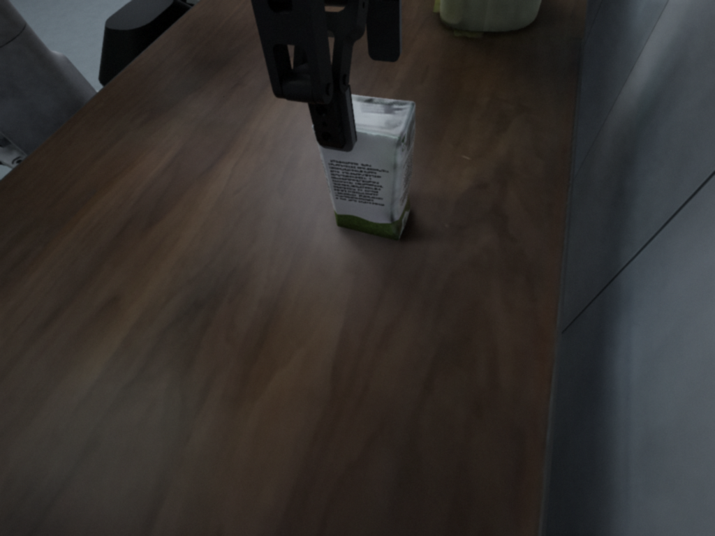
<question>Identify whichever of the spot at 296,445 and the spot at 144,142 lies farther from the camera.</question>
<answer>the spot at 144,142</answer>
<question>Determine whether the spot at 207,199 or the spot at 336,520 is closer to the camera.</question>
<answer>the spot at 336,520</answer>
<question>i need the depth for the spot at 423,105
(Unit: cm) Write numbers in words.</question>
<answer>forty-one centimetres</answer>
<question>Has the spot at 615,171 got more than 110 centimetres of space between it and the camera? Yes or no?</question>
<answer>no</answer>
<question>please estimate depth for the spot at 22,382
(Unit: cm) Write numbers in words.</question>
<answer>twenty-nine centimetres</answer>
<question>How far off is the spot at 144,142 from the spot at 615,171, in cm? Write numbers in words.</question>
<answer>fifty-eight centimetres</answer>
